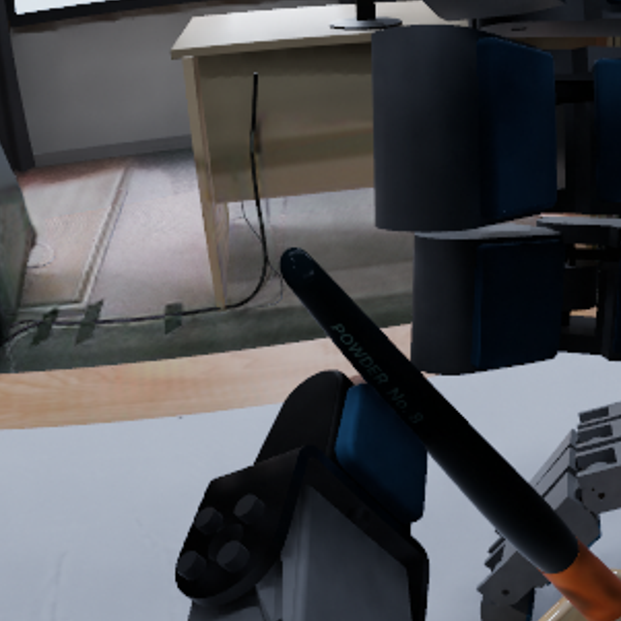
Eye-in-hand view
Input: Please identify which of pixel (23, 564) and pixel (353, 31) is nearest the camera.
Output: Pixel (23, 564).
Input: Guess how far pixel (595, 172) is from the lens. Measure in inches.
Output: Around 3.5 inches.
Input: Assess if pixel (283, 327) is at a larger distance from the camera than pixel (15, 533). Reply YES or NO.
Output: YES.
